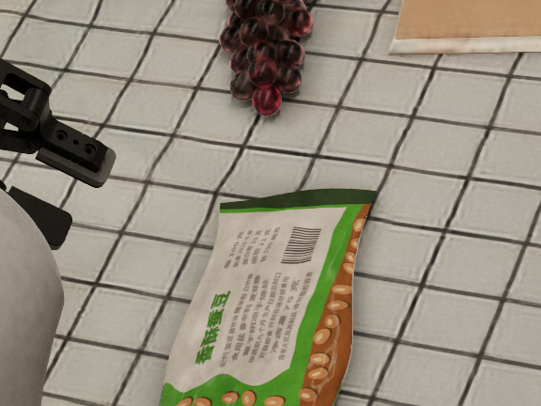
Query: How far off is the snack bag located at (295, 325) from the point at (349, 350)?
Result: 0.03 metres
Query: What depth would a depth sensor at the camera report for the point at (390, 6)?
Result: 1.39 metres
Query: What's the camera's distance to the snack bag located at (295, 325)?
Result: 1.22 metres
